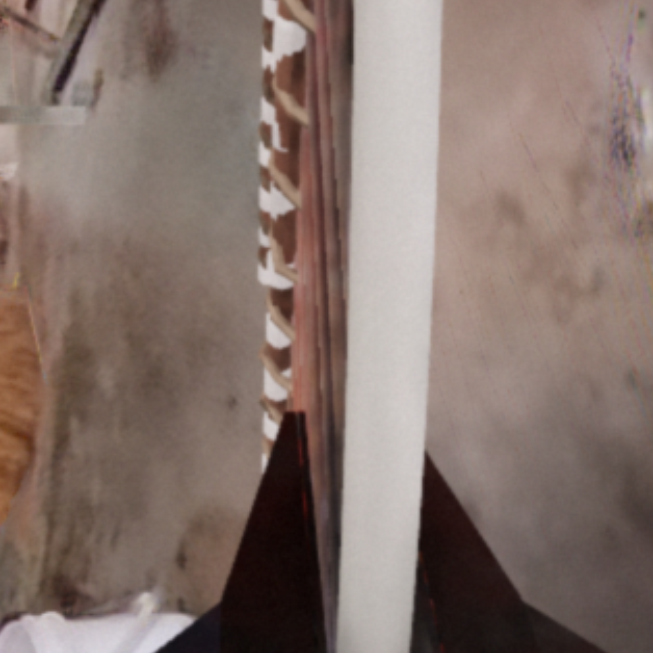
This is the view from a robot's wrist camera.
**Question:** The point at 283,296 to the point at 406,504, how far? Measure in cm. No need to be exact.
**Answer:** Somewhere around 11 cm.

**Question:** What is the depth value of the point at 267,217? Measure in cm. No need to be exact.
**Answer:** About 30 cm from the camera.

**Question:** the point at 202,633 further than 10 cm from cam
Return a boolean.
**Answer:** False

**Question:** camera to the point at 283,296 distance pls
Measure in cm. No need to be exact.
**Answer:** That's 19 cm.

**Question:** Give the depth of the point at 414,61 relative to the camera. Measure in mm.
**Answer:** That's 65 mm.

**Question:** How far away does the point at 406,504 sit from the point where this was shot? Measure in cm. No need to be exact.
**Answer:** 8 cm from the camera.

